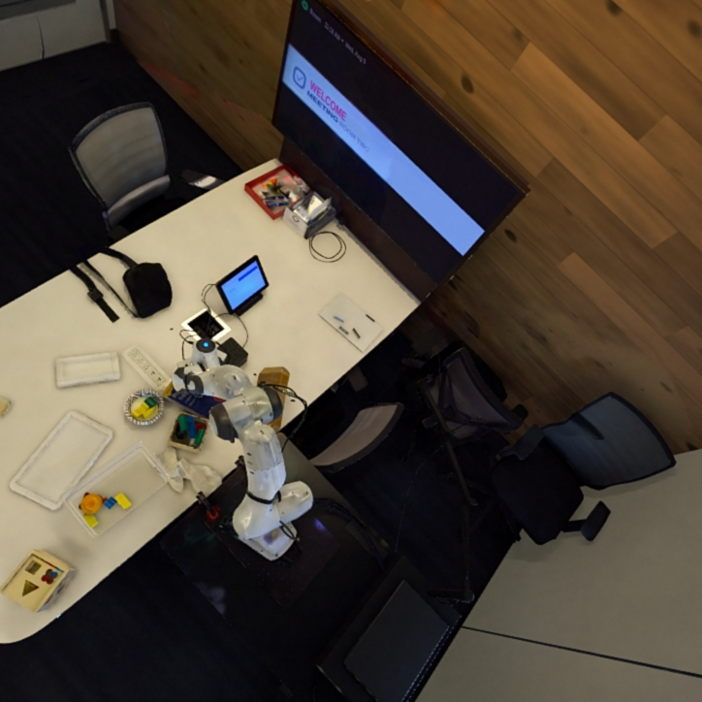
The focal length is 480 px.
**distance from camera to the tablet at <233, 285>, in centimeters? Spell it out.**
two hundred nineteen centimetres

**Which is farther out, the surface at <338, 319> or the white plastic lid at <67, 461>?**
the surface at <338, 319>

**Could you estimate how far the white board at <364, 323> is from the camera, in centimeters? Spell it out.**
two hundred fifty centimetres

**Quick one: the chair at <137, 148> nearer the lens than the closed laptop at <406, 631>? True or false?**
false

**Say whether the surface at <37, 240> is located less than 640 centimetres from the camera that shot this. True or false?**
true

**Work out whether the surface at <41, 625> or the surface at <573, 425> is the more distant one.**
the surface at <573, 425>

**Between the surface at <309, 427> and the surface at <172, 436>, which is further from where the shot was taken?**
the surface at <309, 427>

